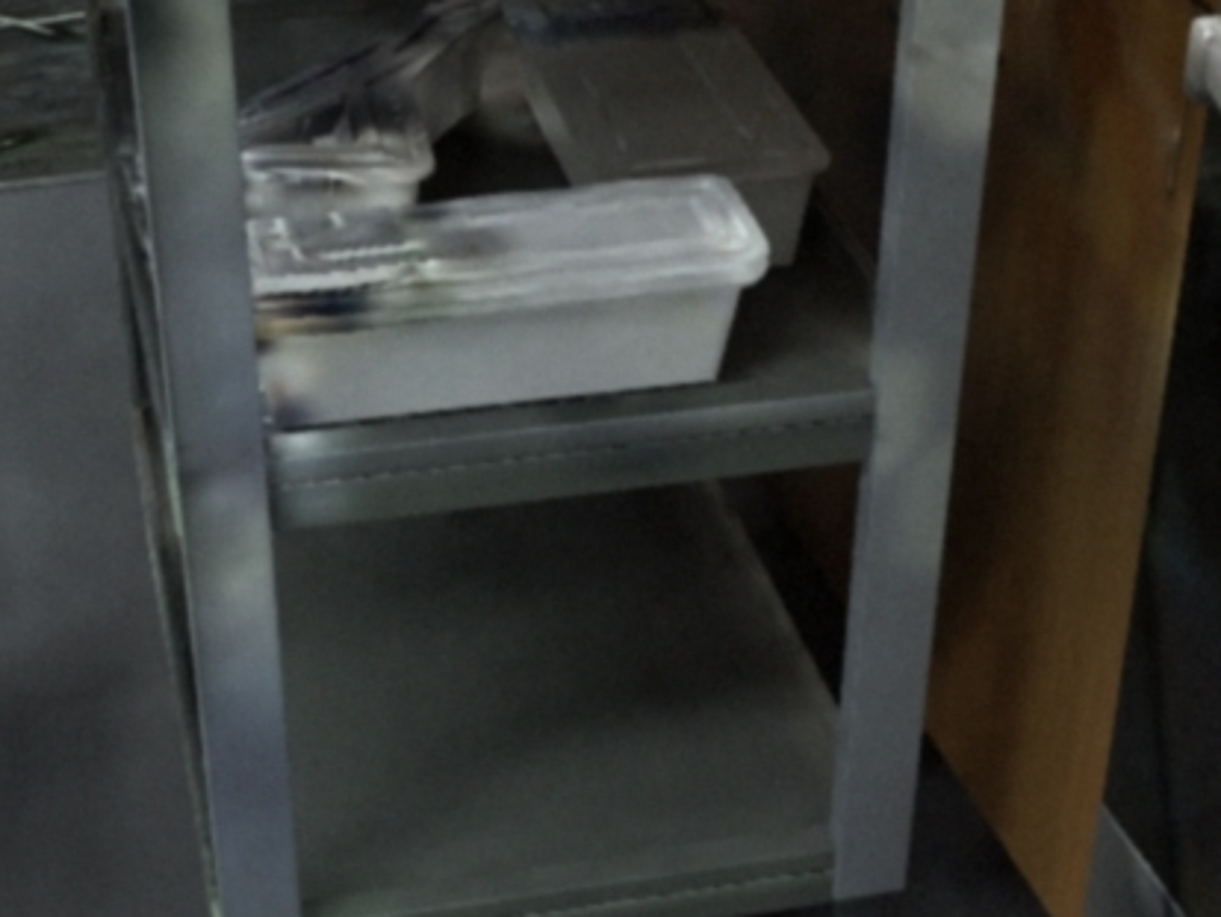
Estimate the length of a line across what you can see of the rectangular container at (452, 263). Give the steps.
Physical span: about 11.4 cm
Edges: (501, 194), (523, 400)
Apparent span = sqrt((523 - 501)^2 + (400 - 194)^2) = 207 px
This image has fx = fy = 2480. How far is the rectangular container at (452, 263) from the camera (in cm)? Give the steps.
Depth = focal length * physical span / apparent span = 2480 * 11.4 / 207 = 136.6 cm
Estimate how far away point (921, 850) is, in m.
1.796
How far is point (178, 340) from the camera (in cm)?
123.3
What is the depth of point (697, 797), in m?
1.609
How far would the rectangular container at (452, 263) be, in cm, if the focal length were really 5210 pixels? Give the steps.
Depth = focal length * physical span / apparent span = 5210 * 11.4 / 207 = 286.9 cm
